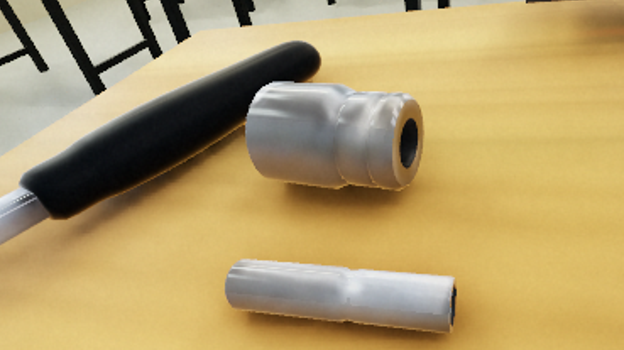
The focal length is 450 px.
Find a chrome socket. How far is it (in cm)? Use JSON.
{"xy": [271, 291], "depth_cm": 9.9}
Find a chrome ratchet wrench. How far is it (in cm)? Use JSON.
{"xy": [83, 176], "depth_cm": 14.0}
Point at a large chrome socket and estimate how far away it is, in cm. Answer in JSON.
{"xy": [283, 131], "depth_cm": 12.6}
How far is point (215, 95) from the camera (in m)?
0.169
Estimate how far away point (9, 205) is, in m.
0.132
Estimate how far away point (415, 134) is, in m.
0.132
